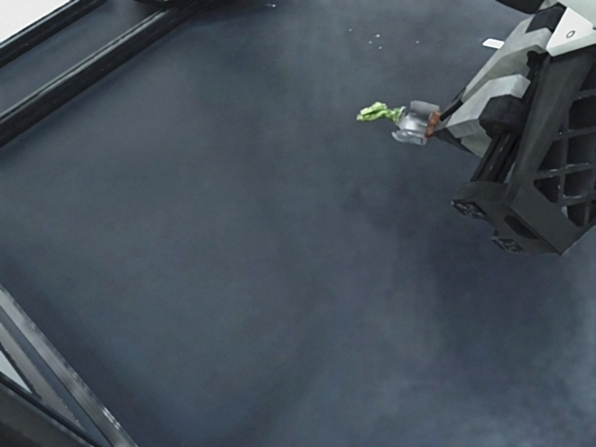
From the lens, the candy @ (x=424, y=121) is about 35.1 centimetres away.
Comparing how far the point at (x=116, y=261) and the point at (x=486, y=372) are from the camera, the farther is the point at (x=116, y=261).
The distance from the camera to the point at (x=72, y=39) is 66.8 centimetres.
The camera sees the point at (x=360, y=18) at a depth of 54.1 centimetres.
Between the point at (x=143, y=135) and the point at (x=476, y=367), the object deeper in the scene is the point at (x=143, y=135).
